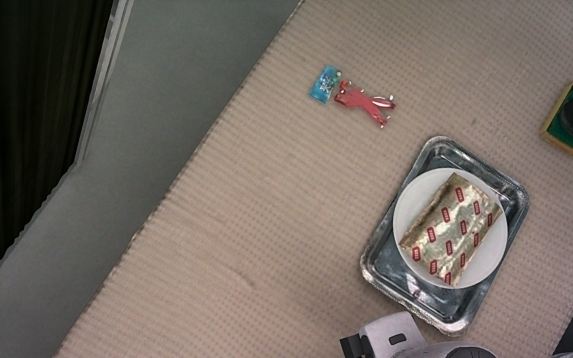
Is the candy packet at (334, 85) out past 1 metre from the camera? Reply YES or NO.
YES.

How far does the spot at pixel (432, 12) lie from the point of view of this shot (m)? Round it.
1.8 metres.

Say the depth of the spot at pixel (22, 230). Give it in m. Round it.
2.2 metres.

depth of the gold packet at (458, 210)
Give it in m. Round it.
1.7 metres.

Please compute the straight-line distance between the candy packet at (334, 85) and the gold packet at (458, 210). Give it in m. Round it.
0.3 metres.

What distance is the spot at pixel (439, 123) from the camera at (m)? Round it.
1.8 metres.

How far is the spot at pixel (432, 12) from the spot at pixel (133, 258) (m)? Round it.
0.6 metres.

